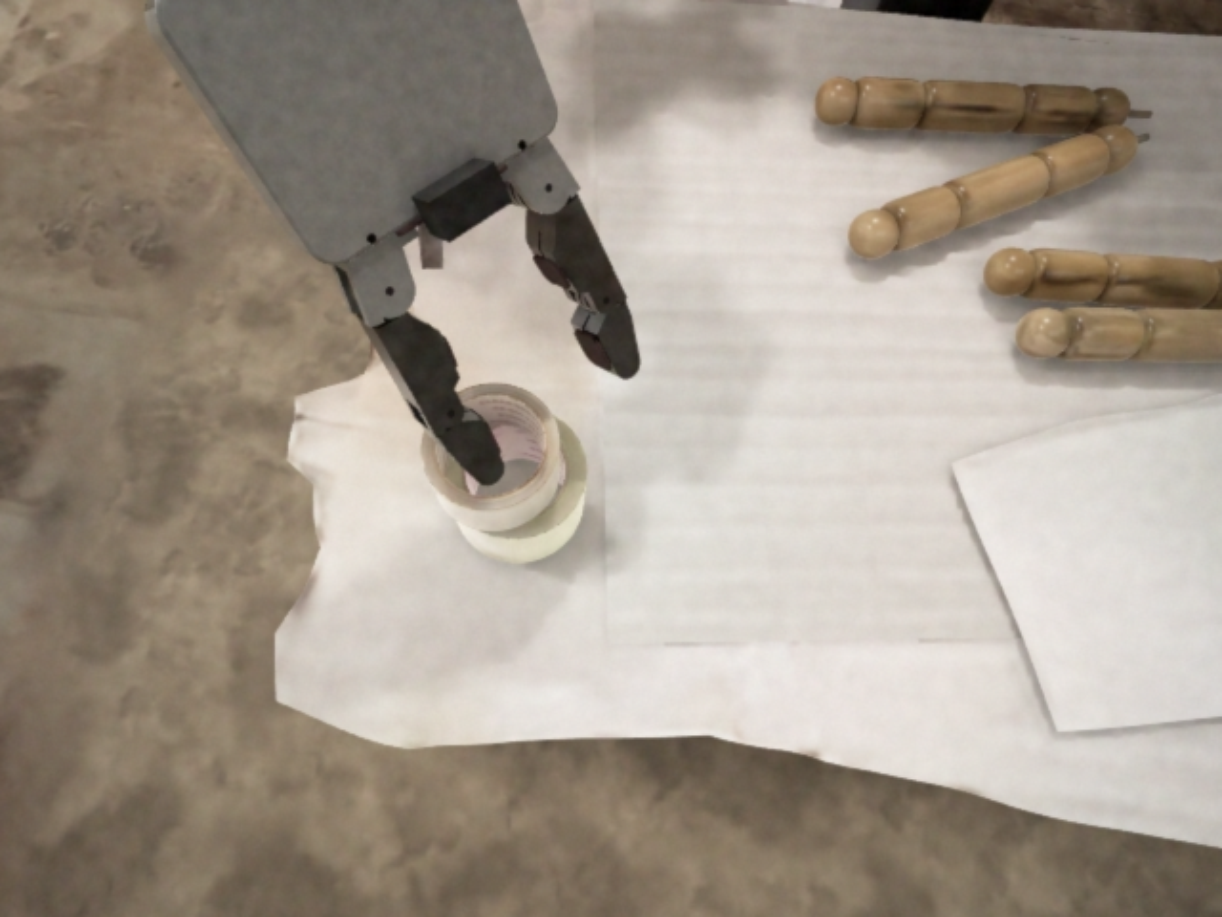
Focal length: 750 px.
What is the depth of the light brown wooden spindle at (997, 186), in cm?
70.4
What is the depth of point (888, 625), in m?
0.60
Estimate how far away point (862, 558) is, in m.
0.62
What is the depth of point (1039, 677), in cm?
58.5
